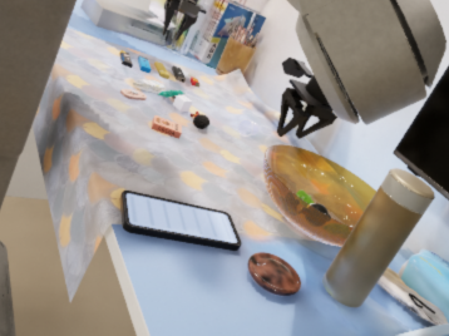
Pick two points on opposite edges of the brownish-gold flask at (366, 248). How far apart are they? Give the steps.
Actual size ≈ 6.6 cm
Edge pixels: (348, 236), (389, 263)
Size in pixels = √((389 − 348)² + (263 − 236)²) = 49 px
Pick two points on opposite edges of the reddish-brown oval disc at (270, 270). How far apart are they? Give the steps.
Actual size ≈ 7.7 cm
Edge pixels: (254, 254), (294, 294)
Size in pixels = √((294 − 254)² + (294 − 254)²) = 57 px
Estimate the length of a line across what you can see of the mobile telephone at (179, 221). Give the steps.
Actual size ≈ 16.8 cm
Edge pixels: (120, 210), (238, 233)
Size in pixels = √((238 − 120)² + (233 − 210)²) = 120 px
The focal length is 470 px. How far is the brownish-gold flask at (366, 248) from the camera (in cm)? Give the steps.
Depth = focal length × actual size ÷ size in pixels = 470 × 6.6 ÷ 49 = 63.3 cm
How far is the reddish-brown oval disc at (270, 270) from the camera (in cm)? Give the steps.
Depth = focal length × actual size ÷ size in pixels = 470 × 7.7 ÷ 57 = 63.5 cm
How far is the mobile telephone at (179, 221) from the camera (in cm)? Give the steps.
Depth = focal length × actual size ÷ size in pixels = 470 × 16.8 ÷ 120 = 65.8 cm
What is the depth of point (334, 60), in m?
0.34
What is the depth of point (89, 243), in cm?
60.2
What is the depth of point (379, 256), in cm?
64.0
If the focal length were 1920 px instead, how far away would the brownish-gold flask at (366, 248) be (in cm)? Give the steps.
Depth = focal length × actual size ÷ size in pixels = 1920 × 6.6 ÷ 49 = 258.6 cm
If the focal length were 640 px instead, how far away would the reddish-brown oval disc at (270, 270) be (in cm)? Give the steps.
Depth = focal length × actual size ÷ size in pixels = 640 × 7.7 ÷ 57 = 86.5 cm
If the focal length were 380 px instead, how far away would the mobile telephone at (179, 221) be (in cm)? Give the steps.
Depth = focal length × actual size ÷ size in pixels = 380 × 16.8 ÷ 120 = 53.2 cm
